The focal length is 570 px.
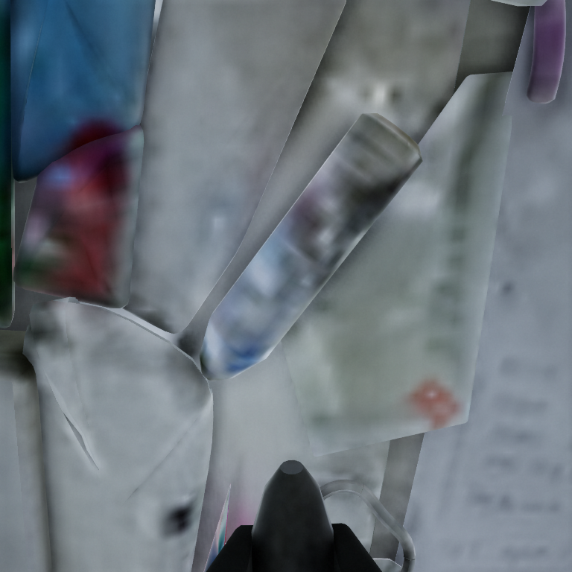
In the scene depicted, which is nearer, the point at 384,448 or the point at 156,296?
the point at 156,296

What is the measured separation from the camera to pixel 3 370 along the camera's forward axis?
12.8 centimetres

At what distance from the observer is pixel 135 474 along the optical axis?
0.142 m

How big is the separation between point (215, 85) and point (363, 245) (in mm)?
51

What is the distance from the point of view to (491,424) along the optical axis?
0.522 feet

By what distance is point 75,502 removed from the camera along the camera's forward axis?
145mm

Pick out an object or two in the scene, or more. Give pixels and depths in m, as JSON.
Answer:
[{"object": "red sachet", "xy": [76, 194], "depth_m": 0.125}, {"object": "white packaging", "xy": [106, 448], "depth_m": 0.139}, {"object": "flat grey packaging", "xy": [257, 50], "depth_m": 0.123}, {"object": "purple strip", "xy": [541, 77], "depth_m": 0.126}]

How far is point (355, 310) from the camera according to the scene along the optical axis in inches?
5.72

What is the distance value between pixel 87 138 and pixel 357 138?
58 millimetres

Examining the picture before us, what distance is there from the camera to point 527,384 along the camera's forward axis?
0.510ft

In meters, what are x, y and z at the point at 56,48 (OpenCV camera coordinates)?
(-0.046, -0.048, 0.115)

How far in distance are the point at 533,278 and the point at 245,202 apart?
7.6 centimetres

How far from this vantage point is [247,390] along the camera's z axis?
0.156 meters

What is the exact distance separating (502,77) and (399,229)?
0.134 feet

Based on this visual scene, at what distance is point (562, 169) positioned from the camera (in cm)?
13.7

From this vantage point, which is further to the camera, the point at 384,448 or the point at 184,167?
the point at 384,448

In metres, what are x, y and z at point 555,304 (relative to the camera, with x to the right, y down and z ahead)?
(0.070, 0.005, 0.148)
